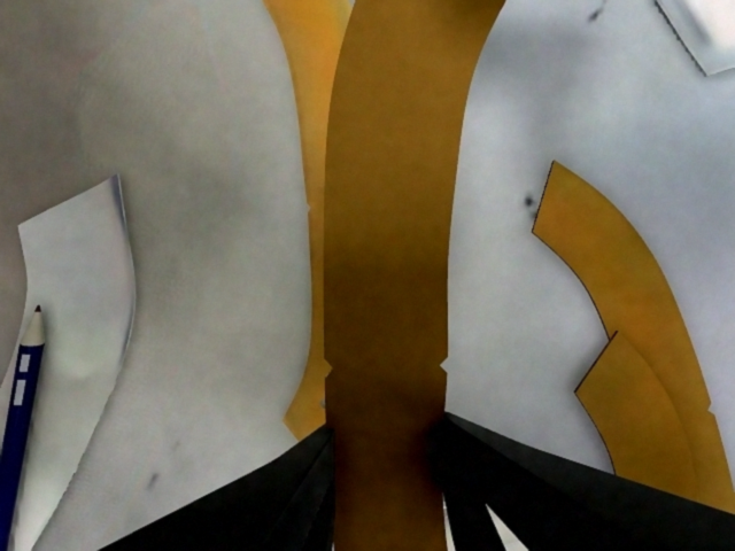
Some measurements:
| TCP lateral offset to the tan template near <612, 249> | Right 9.0 centimetres. |
| end effector centering move for the blue pencil | Left 16.9 centimetres; down 5.2 centimetres. |
| the curved white paper strip near <75, 393> side relative to gripper (left/right) | Left. |
